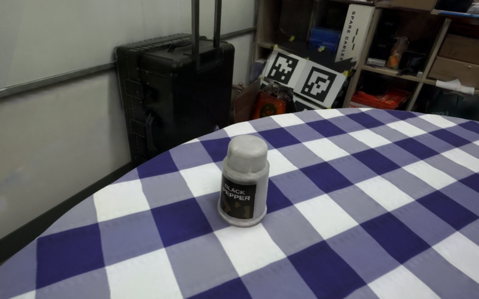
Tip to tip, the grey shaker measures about 7.9 cm.
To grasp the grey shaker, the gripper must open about 3.9 cm.
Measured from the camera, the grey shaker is 21.3 cm away.
